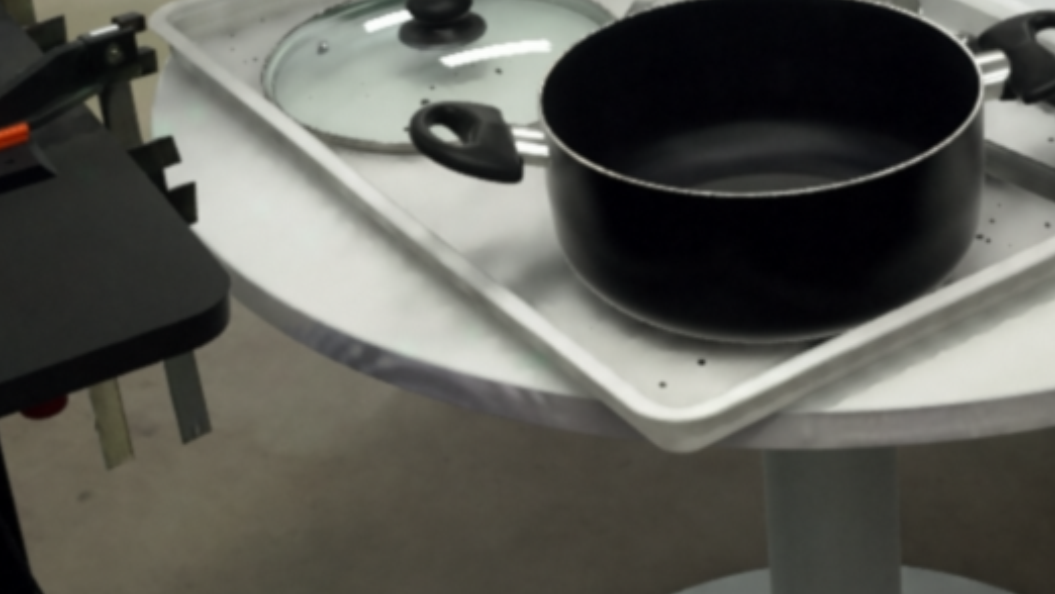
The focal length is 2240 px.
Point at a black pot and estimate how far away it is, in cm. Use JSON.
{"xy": [833, 114], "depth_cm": 135.7}
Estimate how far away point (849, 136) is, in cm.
135.2
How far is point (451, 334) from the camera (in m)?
1.230
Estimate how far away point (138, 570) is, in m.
2.196
